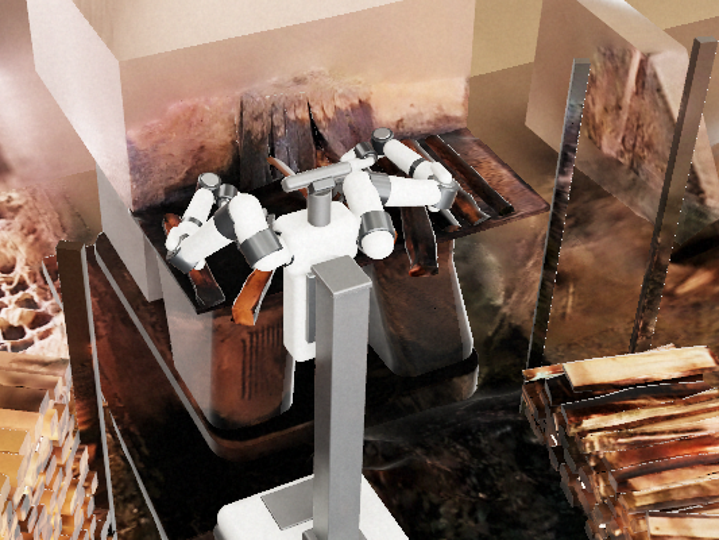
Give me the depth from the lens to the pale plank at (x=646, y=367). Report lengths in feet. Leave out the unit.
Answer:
14.6
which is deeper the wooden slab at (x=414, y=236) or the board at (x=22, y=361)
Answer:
wooden slab
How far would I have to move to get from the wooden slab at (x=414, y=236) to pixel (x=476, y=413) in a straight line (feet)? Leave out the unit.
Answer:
3.0
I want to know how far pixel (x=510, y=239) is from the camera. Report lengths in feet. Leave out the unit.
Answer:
18.5
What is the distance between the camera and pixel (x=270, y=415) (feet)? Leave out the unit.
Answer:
15.0
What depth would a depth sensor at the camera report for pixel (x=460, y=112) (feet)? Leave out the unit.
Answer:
15.4
